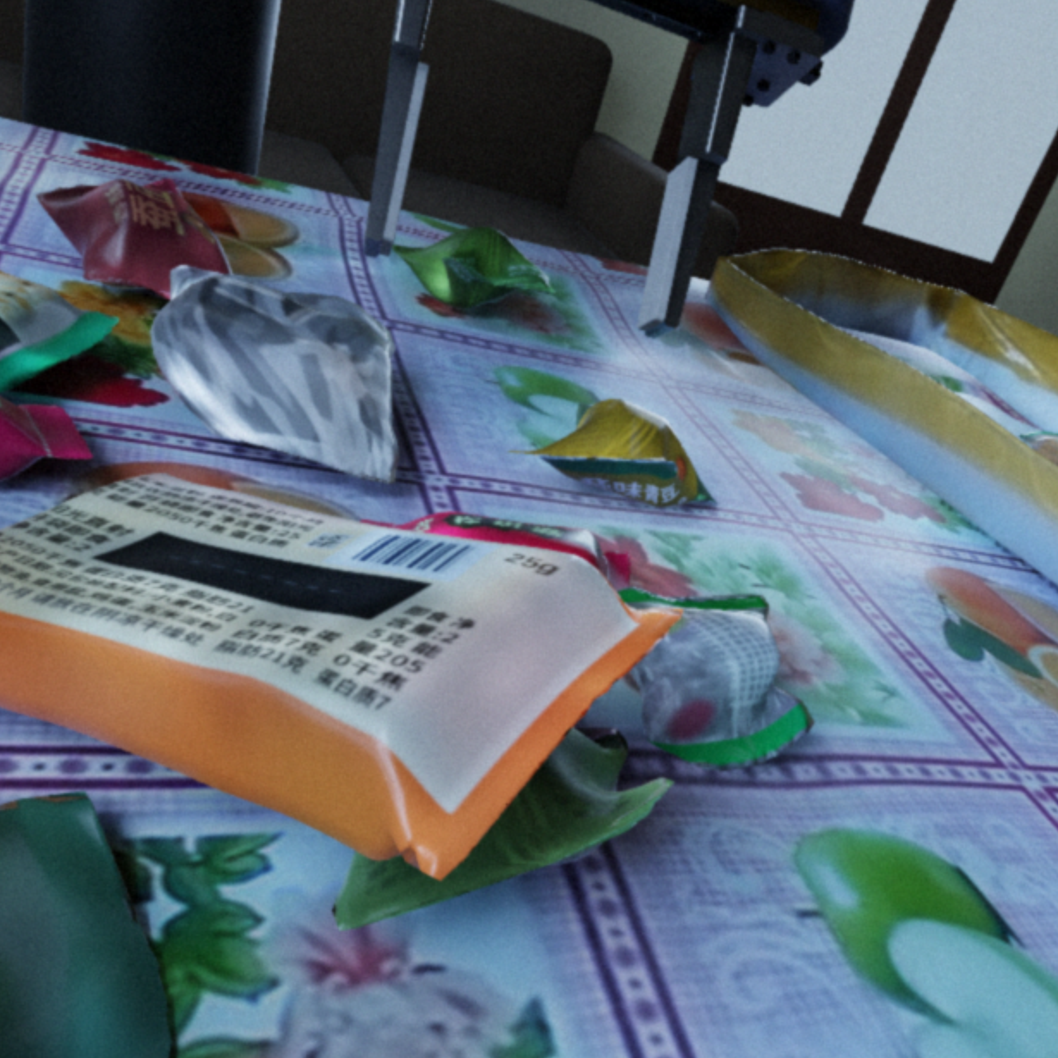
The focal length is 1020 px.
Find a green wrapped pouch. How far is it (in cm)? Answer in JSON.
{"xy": [494, 267], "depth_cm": 42.1}
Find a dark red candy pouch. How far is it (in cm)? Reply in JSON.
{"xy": [112, 229], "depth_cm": 32.1}
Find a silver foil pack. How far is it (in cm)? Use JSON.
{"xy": [303, 382], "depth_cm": 26.5}
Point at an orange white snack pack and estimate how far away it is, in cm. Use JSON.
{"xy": [288, 701], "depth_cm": 12.5}
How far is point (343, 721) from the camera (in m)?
0.12
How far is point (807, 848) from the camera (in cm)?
19.8
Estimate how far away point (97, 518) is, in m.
0.18
